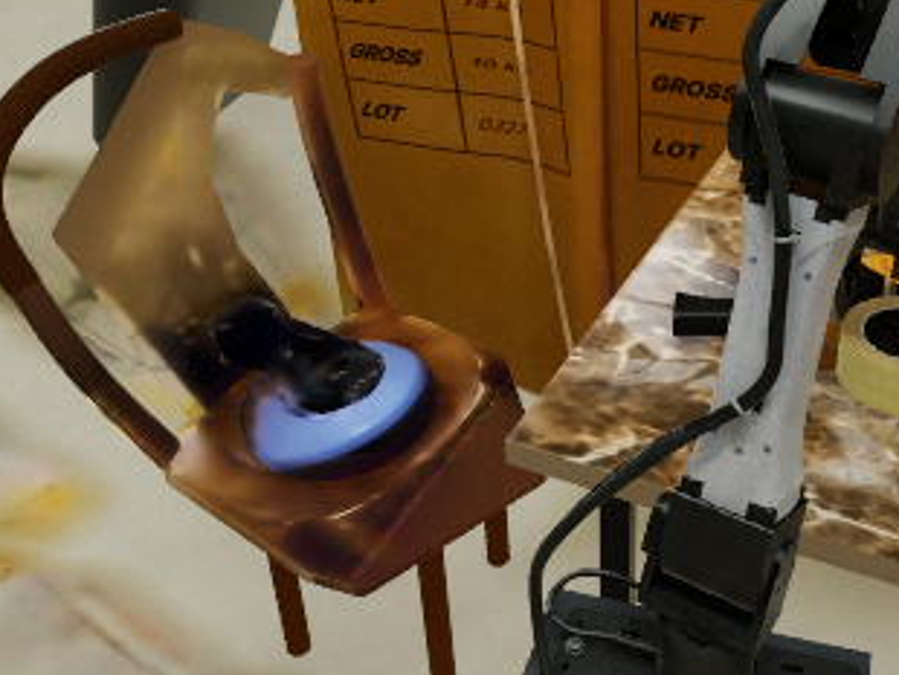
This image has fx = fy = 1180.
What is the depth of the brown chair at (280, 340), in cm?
149.1
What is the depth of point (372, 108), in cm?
194.7
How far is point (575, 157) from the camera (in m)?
1.833
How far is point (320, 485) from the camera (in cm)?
143.1
